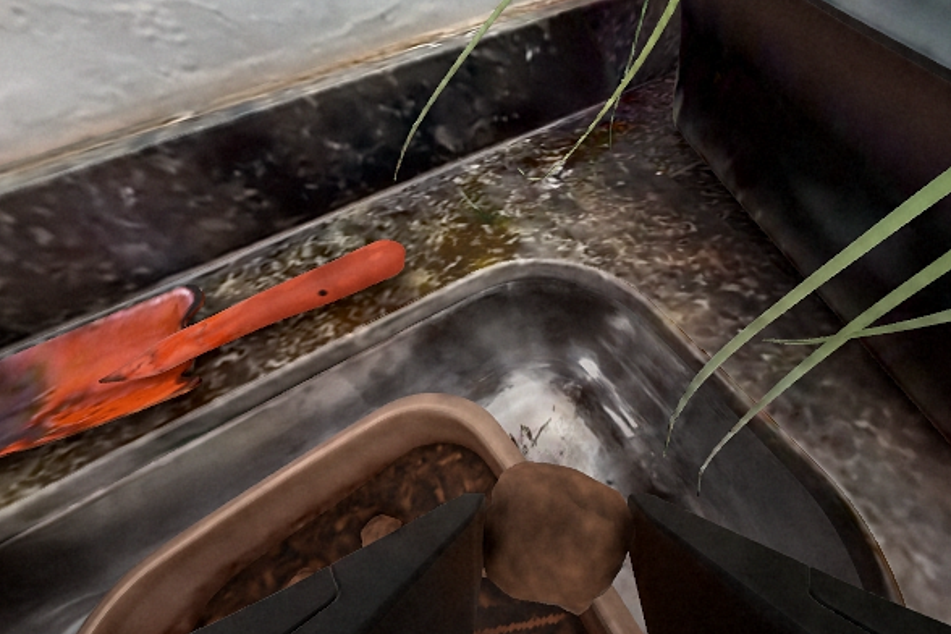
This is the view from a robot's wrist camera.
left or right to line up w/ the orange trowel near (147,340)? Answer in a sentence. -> Measured against the claw, the orange trowel near (147,340) lies left.
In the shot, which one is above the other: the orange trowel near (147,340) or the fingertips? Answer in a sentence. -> In the shot, the orange trowel near (147,340) is above the fingertips.
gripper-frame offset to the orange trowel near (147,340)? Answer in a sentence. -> The fingertips will meet the orange trowel near (147,340) after a gripper-frame move of 23.9 cm to the left, 2.2 cm up and 17.3 cm forward.
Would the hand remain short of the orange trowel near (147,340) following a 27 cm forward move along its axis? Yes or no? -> No
